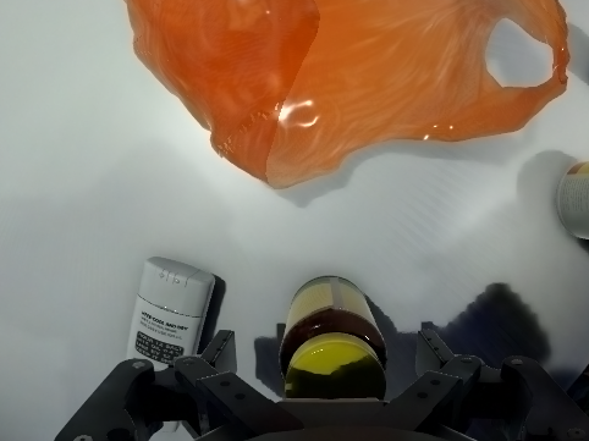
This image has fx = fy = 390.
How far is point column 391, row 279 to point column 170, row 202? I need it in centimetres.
15.4 centimetres
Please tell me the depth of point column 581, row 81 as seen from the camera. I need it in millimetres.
223 millimetres
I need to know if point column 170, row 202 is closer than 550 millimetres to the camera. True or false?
true
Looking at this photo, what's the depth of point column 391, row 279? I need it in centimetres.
24.2 centimetres
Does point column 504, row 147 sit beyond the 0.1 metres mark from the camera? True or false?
true
